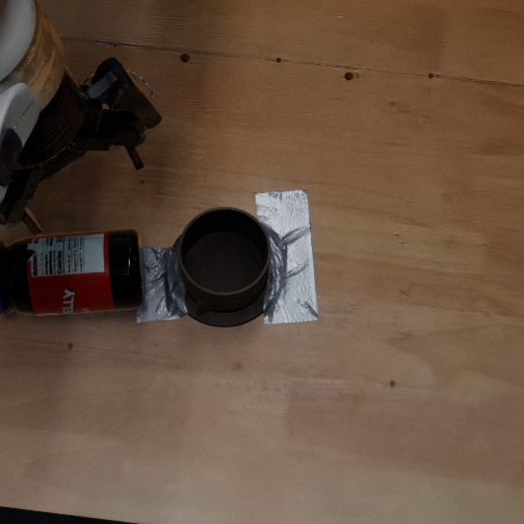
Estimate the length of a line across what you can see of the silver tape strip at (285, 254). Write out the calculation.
Physical size ≈ 12.5 cm
Edge pixels: (281, 192), (291, 322)
Size in the image = √((291 − 281)² + (322 − 192)²) = 130 px
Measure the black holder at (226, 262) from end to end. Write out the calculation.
Physical size ≈ 11.2 cm
Edge pixels: (213, 208), (239, 325)
Size in the image = √((239 − 213)² + (325 − 208)²) = 120 px
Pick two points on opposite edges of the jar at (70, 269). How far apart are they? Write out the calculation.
Physical size ≈ 7.1 cm
Edge pixels: (68, 232), (74, 313)
Size in the image = √((74 − 68)² + (313 − 232)²) = 81 px
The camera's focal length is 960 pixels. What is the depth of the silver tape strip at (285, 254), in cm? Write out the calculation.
Depth = focal length × physical size / size in the image = 960 × 12.5 / 130 = 92.3 cm
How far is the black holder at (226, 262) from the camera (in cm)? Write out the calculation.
Depth = focal length × physical size / size in the image = 960 × 11.2 / 120 = 89.6 cm
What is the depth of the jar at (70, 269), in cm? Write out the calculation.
Depth = focal length × physical size / size in the image = 960 × 7.1 / 81 = 84.1 cm
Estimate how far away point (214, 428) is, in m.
0.852
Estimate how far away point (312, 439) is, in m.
0.848
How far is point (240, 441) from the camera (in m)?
0.849
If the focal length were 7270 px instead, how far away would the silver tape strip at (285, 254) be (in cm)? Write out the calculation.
Depth = focal length × physical size / size in the image = 7270 × 12.5 / 130 = 699.0 cm
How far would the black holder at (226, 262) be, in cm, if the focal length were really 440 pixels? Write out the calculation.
Depth = focal length × physical size / size in the image = 440 × 11.2 / 120 = 41.1 cm
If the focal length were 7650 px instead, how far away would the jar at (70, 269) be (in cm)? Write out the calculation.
Depth = focal length × physical size / size in the image = 7650 × 7.1 / 81 = 670.6 cm
